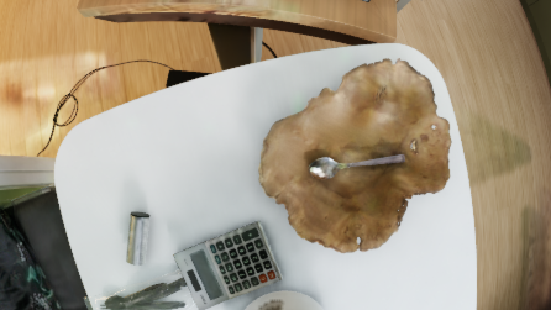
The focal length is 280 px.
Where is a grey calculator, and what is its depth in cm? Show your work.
Position in the image: (222, 259)
Endpoints: (185, 283), (271, 249)
Span in pixels = √((271 - 185)² + (283 - 249)²) = 92 px
True span ≈ 14.3 cm
Depth = focal length · true span / span in pixels = 280 · 14.3 / 92 = 43.5 cm
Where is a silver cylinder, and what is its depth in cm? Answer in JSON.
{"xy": [134, 242], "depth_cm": 40.2}
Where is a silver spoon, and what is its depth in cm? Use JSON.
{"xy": [318, 168], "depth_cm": 40.6}
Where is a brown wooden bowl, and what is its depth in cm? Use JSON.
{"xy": [394, 98], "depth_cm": 37.1}
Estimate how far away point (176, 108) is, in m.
0.42
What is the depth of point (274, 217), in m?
0.43
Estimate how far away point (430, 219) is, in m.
0.43
